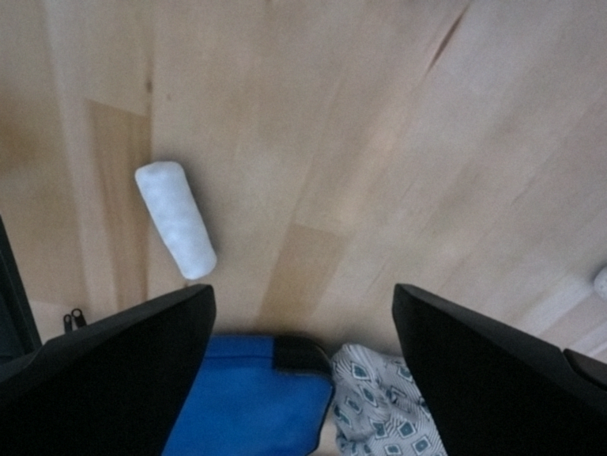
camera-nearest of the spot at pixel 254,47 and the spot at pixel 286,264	the spot at pixel 254,47
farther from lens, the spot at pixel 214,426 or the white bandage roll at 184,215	the spot at pixel 214,426
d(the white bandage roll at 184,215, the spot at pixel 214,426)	18.1 cm
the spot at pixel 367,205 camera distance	18.5 cm
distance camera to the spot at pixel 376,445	25.6 cm
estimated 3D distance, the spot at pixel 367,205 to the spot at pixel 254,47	11.2 cm
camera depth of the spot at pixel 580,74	14.5 cm
